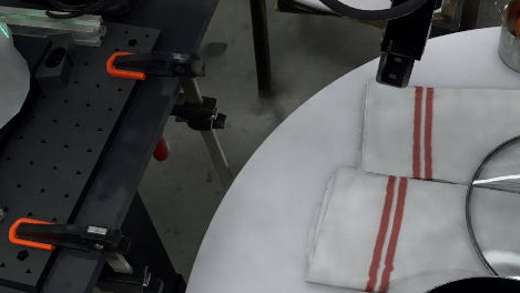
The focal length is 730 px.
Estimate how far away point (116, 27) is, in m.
0.826
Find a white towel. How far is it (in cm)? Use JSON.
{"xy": [409, 229], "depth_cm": 86.2}
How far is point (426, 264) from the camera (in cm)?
82.7
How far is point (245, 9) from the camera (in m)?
2.108
